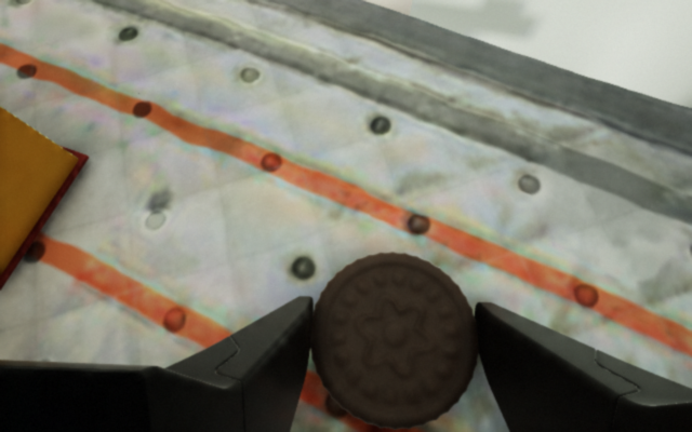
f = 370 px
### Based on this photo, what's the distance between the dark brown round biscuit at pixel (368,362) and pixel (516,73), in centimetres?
Roughly 13.9 cm.

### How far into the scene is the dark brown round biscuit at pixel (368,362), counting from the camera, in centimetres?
Depth: 10.0 cm.

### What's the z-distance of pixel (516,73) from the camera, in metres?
Depth: 0.163 m.

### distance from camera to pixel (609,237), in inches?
Around 5.5 in.

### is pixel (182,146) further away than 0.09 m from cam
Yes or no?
yes

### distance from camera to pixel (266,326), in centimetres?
I'd estimate 8.0 cm.

